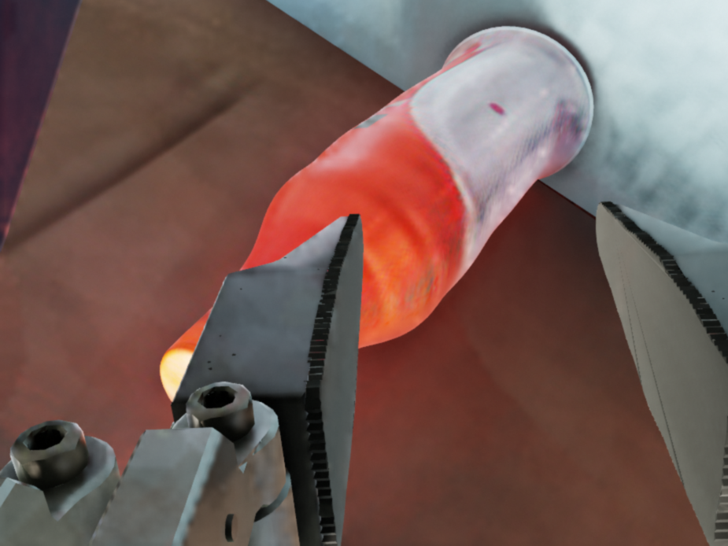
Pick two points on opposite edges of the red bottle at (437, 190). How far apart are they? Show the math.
Real span ≈ 8.0 cm
Edge pixels: (362, 121), (488, 238)
Span in pixels = √((488 - 362)² + (238 - 121)²) = 172 px
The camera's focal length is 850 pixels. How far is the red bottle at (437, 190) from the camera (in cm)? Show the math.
Depth = focal length × real span / span in pixels = 850 × 8.0 / 172 = 39.5 cm
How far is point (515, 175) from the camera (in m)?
0.42
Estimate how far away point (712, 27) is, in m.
0.44
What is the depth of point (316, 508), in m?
0.08
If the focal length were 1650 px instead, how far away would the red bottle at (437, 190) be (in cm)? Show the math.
Depth = focal length × real span / span in pixels = 1650 × 8.0 / 172 = 76.7 cm
